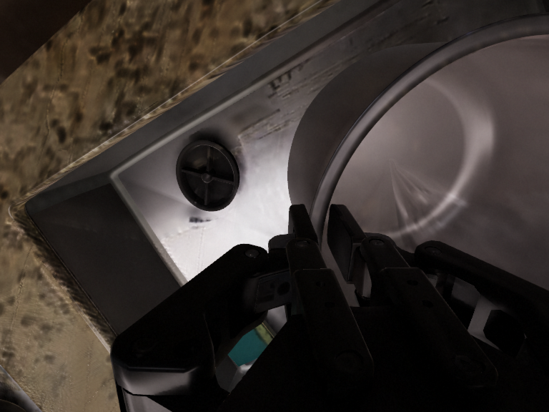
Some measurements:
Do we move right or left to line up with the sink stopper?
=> left
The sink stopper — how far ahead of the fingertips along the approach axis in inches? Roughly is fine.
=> 11
